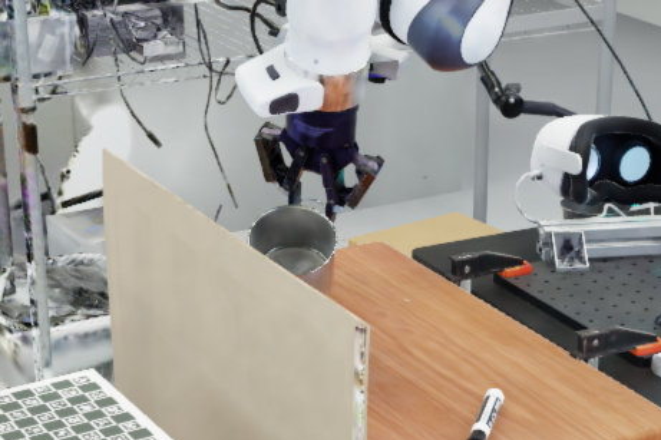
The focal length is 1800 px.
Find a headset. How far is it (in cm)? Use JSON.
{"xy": [571, 144], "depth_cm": 216.5}
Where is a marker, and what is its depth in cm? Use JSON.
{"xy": [482, 423], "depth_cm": 169.6}
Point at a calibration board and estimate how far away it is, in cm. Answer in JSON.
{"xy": [78, 423], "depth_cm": 168.1}
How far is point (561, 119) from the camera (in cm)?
221.6
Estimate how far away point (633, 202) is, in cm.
224.6
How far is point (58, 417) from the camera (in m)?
1.692
